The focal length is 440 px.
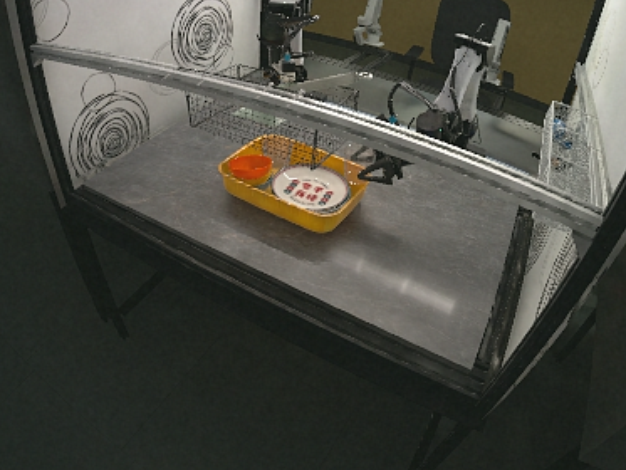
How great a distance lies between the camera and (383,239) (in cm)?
102.9

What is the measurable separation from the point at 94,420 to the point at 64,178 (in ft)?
2.85

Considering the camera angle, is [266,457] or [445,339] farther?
[266,457]

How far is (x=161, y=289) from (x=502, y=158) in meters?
1.47

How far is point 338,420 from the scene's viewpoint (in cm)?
144.3

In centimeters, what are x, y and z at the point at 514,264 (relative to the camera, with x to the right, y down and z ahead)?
(51.7, 7.2, 103.6)

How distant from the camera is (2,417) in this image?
1.28 metres

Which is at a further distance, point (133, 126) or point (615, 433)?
point (133, 126)

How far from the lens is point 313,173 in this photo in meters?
1.16

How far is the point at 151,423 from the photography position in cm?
136.7

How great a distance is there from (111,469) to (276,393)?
0.66 meters

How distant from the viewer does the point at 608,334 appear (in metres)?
0.84

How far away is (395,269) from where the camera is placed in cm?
95.7

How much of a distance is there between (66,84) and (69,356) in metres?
1.08

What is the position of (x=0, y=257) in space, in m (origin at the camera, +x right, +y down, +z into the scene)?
(-1.635, 0.099, 1.878)

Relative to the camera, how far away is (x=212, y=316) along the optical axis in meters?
1.75

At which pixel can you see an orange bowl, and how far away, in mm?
(254, 161), 1138 mm

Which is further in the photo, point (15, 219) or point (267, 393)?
point (15, 219)
